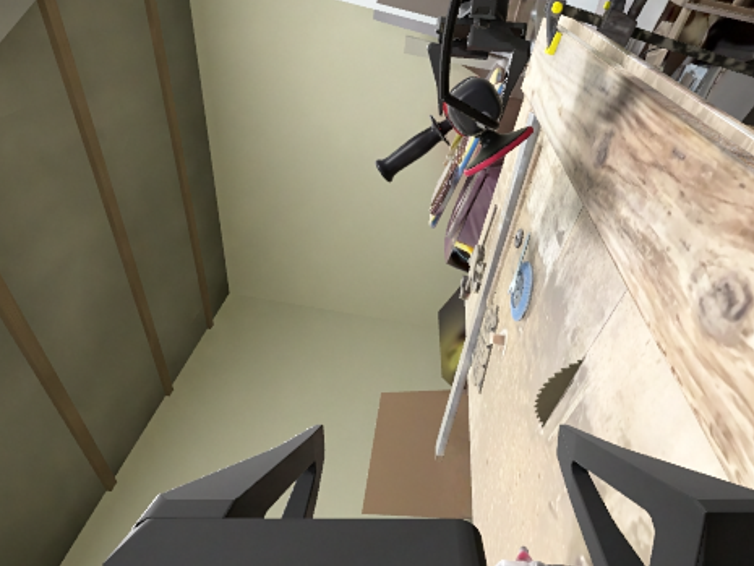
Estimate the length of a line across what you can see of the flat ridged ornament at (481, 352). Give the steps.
Real span ≈ 21.0 cm
Endpoints: (473, 385), (494, 302)
Span in pixels = √((494 − 473)² + (385 − 302)²) = 86 px
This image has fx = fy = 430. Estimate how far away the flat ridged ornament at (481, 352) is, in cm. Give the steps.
Distance from the camera = focal length × real span / span in pixels = 430 × 21.0 / 86 = 105.0 cm
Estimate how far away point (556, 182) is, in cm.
70.6
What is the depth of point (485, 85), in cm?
39.6
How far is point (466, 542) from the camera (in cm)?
8.0
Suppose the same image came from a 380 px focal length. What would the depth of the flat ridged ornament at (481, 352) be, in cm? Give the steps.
Distance from the camera = focal length × real span / span in pixels = 380 × 21.0 / 86 = 92.8 cm
